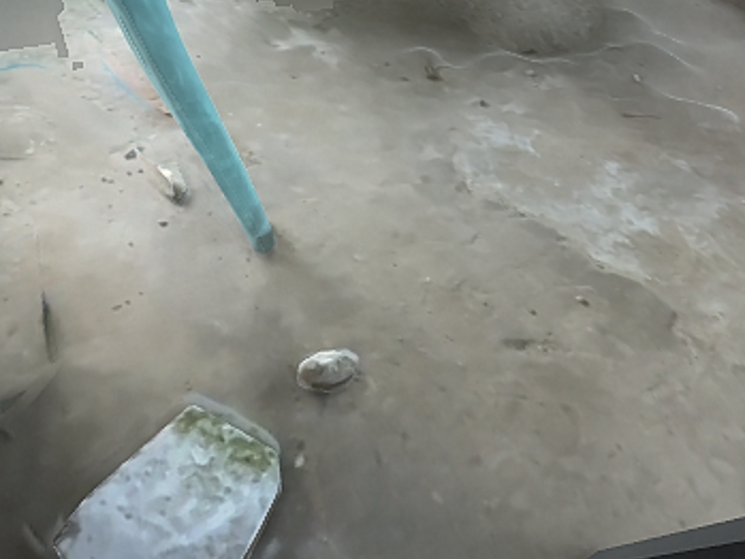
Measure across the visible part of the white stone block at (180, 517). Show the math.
Real size: about 14.0 cm
Opposite edges: (107, 477), (249, 556)
Size in the image = sqrt((249 - 107)^2 + (556 - 477)^2) = 162 px
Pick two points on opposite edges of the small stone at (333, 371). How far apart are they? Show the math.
Real size: about 6.7 cm
Opposite edges: (297, 371), (356, 371)
Size in the image = 356 - 297 = 59 px
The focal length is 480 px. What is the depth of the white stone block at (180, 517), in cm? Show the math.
Distance from the camera = focal length * real size / size in the image = 480 * 14.0 / 162 = 41.5 cm
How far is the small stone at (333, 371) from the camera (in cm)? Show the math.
Distance from the camera = focal length * real size / size in the image = 480 * 6.7 / 59 = 54.5 cm
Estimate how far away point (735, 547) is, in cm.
27.8
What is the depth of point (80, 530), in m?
0.370
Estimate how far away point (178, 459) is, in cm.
44.7
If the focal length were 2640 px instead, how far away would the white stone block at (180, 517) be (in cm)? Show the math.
Distance from the camera = focal length * real size / size in the image = 2640 * 14.0 / 162 = 228.1 cm
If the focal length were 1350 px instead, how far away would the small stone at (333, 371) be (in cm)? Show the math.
Distance from the camera = focal length * real size / size in the image = 1350 * 6.7 / 59 = 153.3 cm
